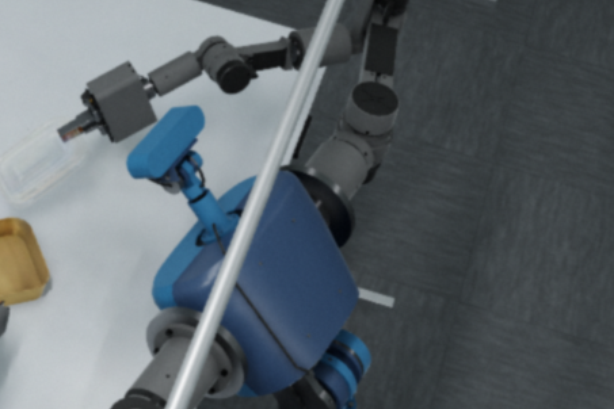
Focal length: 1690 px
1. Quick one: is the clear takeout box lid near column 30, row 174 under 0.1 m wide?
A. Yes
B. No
B
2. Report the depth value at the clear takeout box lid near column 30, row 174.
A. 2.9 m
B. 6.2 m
A
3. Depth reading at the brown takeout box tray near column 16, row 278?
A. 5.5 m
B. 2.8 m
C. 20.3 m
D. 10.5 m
B
